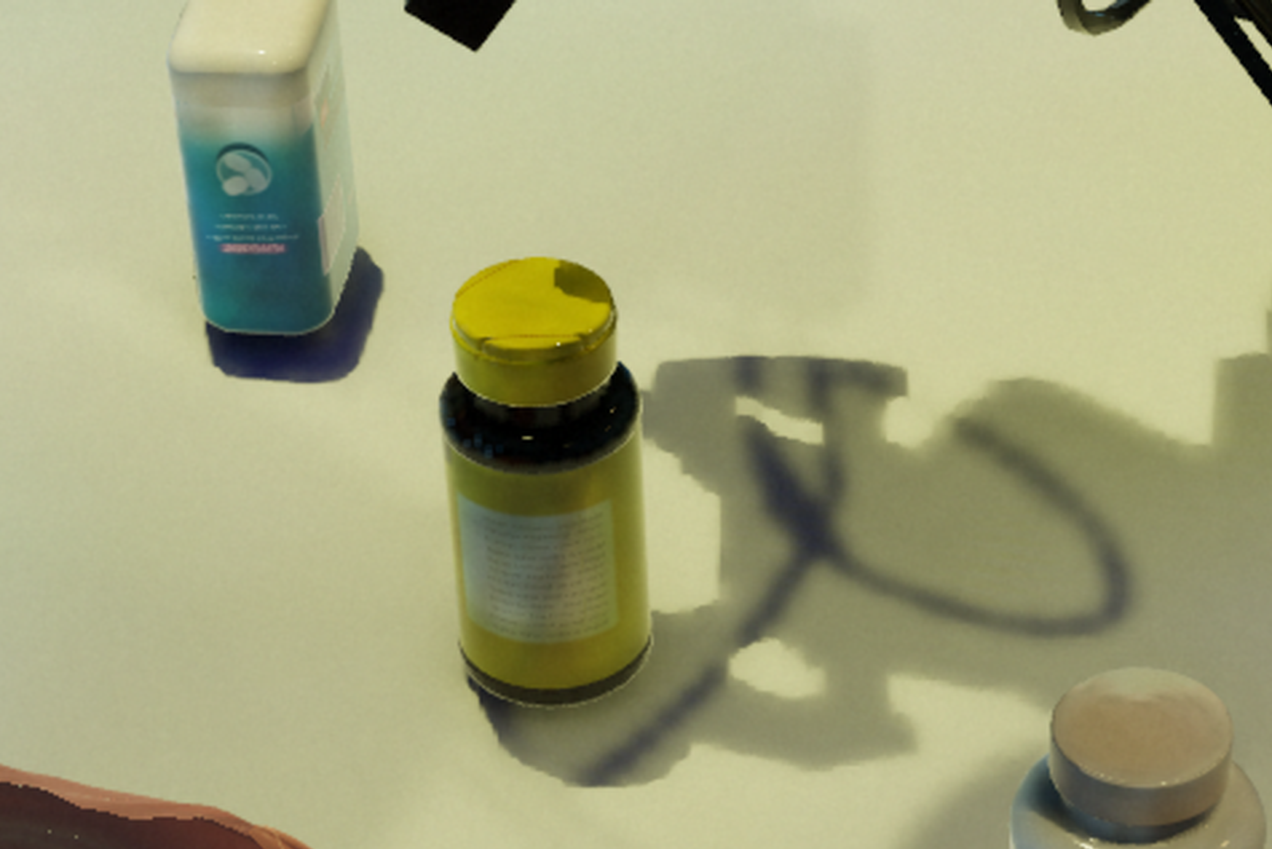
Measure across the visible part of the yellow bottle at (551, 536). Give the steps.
True span ≈ 4.8 cm
Edges: (450, 543), (644, 531)
Span in pixels = sqrt((644 - 450)^2 + (543 - 531)^2) = 194 px
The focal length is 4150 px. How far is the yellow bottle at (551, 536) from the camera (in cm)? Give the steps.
Distance = focal length * true span / span in pixels = 4150 * 4.8 / 194 = 102.7 cm
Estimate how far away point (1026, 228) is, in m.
1.22
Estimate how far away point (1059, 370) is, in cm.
116.1
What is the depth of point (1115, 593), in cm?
108.4
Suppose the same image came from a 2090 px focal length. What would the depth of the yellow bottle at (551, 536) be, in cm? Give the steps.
Distance = focal length * true span / span in pixels = 2090 * 4.8 / 194 = 51.7 cm
